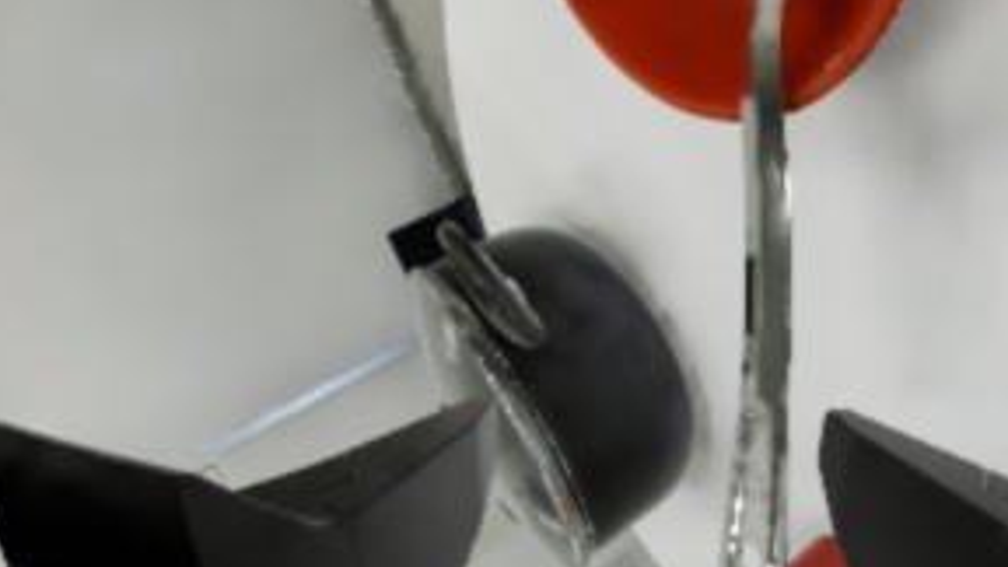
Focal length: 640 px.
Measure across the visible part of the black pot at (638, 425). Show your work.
Real size ≈ 21.2 cm
Edges: (504, 231), (664, 502)
Apparent size = √((664 − 504)² + (502 − 231)²) = 315 px
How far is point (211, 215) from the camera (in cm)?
108.1
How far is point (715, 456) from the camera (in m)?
0.431
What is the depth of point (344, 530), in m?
0.054
